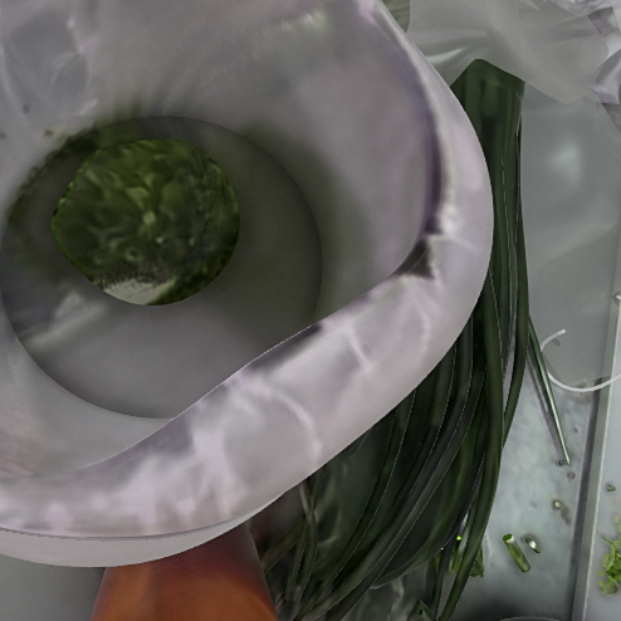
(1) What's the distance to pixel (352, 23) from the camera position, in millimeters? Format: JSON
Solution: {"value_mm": 132}
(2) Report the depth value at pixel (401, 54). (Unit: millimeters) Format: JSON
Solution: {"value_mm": 126}
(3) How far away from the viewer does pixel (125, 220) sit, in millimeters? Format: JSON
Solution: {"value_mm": 174}
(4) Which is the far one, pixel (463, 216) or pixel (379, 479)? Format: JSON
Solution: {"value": "pixel (379, 479)"}
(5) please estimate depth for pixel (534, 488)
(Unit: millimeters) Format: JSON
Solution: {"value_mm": 290}
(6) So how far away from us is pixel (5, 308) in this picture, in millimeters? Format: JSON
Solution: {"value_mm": 188}
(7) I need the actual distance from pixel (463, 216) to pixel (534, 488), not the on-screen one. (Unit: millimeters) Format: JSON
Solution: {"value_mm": 230}
